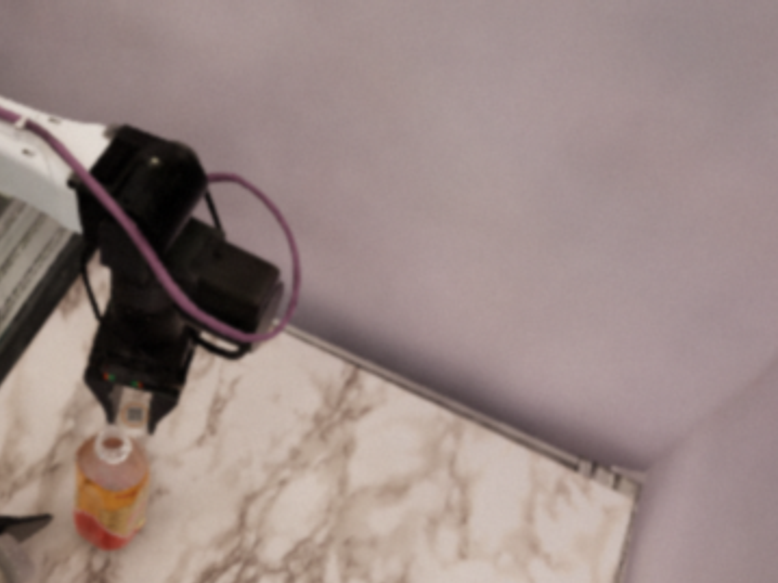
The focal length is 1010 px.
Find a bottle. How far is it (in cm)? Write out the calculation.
Pixel: (105, 523)
Opposite edges: (74, 485), (149, 490)
Size in pixels = √((149 - 74)² + (490 - 485)²) = 75 px
Actual size ≈ 7.0 cm
Distance from the camera = focal length × actual size / size in pixels = 1010 × 7.0 / 75 = 94.3 cm
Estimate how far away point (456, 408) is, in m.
1.217
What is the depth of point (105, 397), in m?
0.832
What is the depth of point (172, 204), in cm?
66.4
